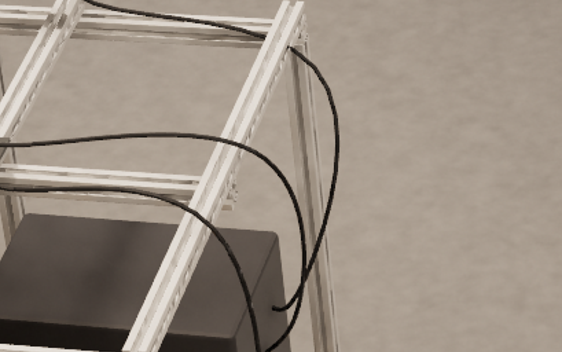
Q1. how far away is the point at 173,227 from the camera in this shot
Measure in metres. No need to be exact. Format: JSON
A1. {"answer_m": 3.3}

Q2. So how far away from us is the point at 191,54 in this picture? Measure in metres. No need to be exact. Format: JSON
A2. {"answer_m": 4.4}

Q3. Tell me if the point at 392,96 is farther away than the point at 311,270. Format: JSON
A3. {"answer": true}

Q4. Need to know the nearer one: the point at 162,46 or the point at 41,191. Format: JSON
A4. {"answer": "point at 41,191"}

Q5. distance from camera to the point at 415,252? Measure in metres. No need to be exact. Format: JSON
A5. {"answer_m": 4.0}

Q6. Tell me the distance between the point at 311,270 and the point at 162,46. Measure in metres. No need to be exact. Format: JSON
A6. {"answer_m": 1.1}

